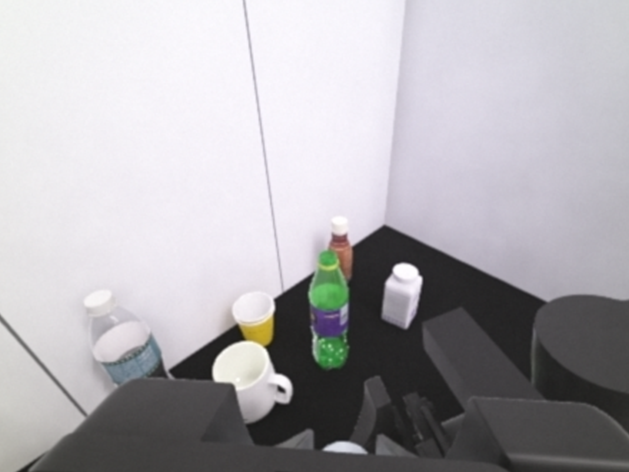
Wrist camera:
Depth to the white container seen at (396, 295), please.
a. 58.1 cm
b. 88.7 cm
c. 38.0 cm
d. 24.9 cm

a. 58.1 cm

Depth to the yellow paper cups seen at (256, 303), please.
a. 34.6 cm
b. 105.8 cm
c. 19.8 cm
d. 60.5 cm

d. 60.5 cm

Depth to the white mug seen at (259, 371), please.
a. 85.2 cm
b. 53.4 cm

b. 53.4 cm

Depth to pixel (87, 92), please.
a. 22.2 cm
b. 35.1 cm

b. 35.1 cm

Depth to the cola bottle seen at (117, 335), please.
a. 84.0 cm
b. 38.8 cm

b. 38.8 cm

